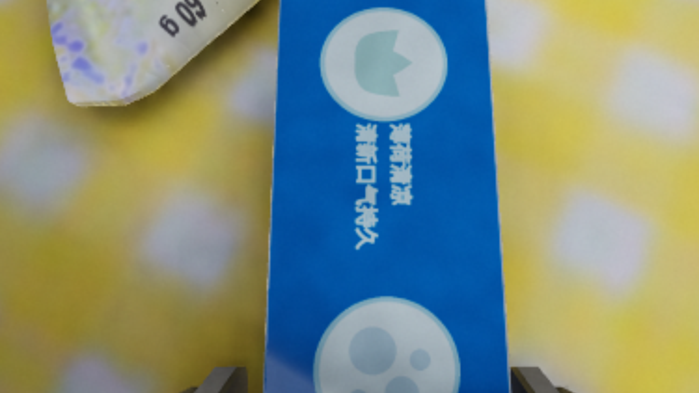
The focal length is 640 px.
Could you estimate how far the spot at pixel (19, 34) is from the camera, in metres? 0.210 m
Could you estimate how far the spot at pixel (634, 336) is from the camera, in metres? 0.178 m
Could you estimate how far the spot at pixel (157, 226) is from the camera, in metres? 0.191 m
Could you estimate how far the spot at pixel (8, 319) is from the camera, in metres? 0.184 m
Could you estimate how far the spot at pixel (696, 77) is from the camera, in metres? 0.200 m
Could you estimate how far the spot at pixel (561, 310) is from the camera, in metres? 0.180 m
